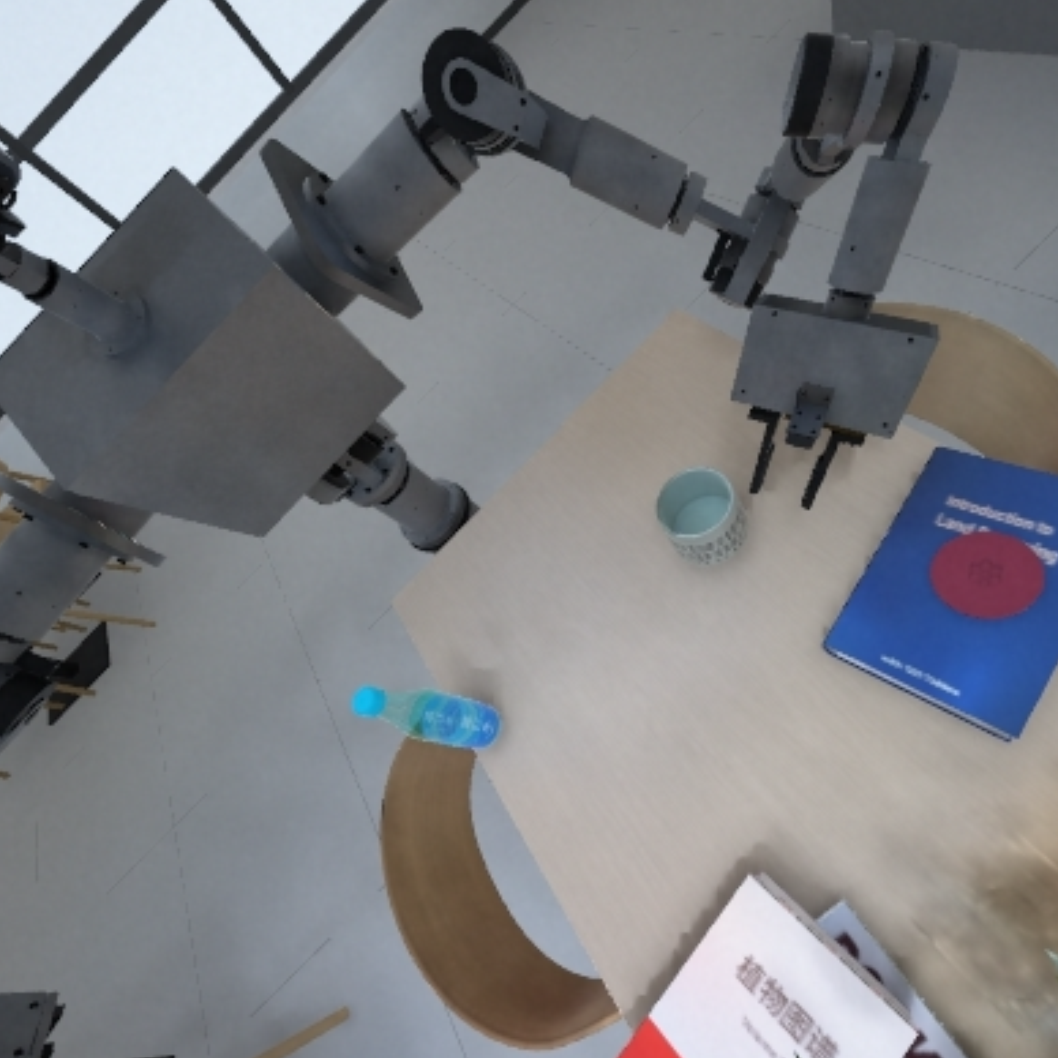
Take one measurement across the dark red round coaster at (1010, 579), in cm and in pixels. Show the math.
Physical span ~ 8.7 cm
Opposite edges: (987, 531), (987, 618)
Apparent span = 618 - 531 = 87 px
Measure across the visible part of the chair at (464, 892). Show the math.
Physical span ~ 41.4 cm
Opposite edges: (392, 763), (552, 1049)
Apparent span = sqrt((552 - 392)**2 + (1049 - 763)**2) = 328 px
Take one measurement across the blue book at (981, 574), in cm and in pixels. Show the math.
Physical span ~ 25.7 cm
Opposite edges: (917, 697), (1038, 469)
Apparent span = sqrt((1038 - 917)**2 + (697 - 469)**2) = 258 px
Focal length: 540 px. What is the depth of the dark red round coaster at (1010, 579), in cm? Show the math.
Depth = focal length * physical span / apparent span = 540 * 8.7 / 87 = 54.0 cm
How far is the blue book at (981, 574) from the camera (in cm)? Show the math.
Depth = focal length * physical span / apparent span = 540 * 25.7 / 258 = 53.8 cm
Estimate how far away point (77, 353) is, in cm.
52.0
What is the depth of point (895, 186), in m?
0.366
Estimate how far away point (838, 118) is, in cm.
35.0
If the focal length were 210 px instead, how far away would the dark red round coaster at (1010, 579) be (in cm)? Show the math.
Depth = focal length * physical span / apparent span = 210 * 8.7 / 87 = 21.0 cm
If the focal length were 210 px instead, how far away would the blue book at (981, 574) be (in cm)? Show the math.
Depth = focal length * physical span / apparent span = 210 * 25.7 / 258 = 20.9 cm
